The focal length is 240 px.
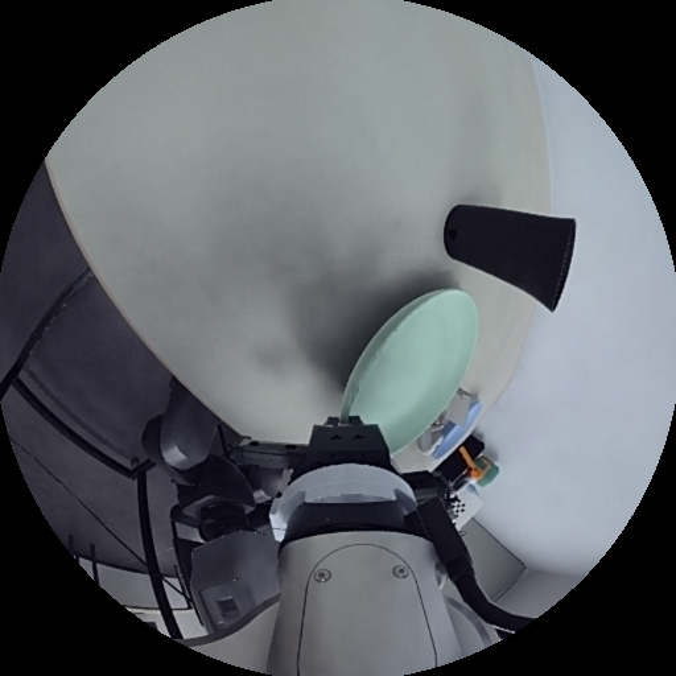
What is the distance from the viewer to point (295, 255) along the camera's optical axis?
140mm

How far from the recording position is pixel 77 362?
55.5cm

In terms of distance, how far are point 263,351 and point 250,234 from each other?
79mm

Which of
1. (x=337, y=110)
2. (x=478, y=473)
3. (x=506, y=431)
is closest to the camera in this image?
(x=337, y=110)

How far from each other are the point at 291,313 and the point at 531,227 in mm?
195

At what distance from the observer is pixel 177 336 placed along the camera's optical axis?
0.397 ft

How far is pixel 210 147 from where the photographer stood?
0.082 meters

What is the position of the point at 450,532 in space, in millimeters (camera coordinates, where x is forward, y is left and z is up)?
(47, -33, -57)

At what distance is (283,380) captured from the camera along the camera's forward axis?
181 mm

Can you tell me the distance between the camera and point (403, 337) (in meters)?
0.202

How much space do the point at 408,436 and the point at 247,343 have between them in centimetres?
22.3

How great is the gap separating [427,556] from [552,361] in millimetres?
948

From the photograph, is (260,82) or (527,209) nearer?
(260,82)

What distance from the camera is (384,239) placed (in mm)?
170

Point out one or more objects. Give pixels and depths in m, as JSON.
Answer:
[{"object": "black cup", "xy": [520, 247], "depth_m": 0.134}, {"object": "green plate", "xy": [407, 384], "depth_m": 0.243}]

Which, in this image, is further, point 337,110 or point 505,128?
point 505,128

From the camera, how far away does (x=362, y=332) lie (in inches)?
7.97

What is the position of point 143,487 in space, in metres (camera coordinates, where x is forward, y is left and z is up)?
(0.725, 0.971, -0.747)
